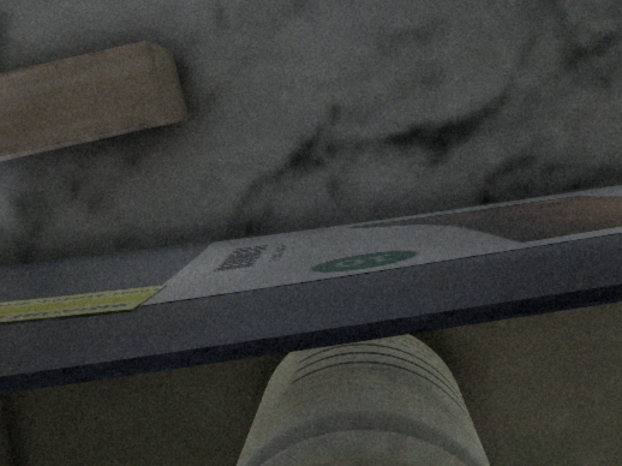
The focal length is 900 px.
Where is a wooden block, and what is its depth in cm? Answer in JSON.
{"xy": [5, 130], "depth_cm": 17.5}
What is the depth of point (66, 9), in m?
0.196
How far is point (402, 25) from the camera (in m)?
0.197
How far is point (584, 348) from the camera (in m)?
0.209
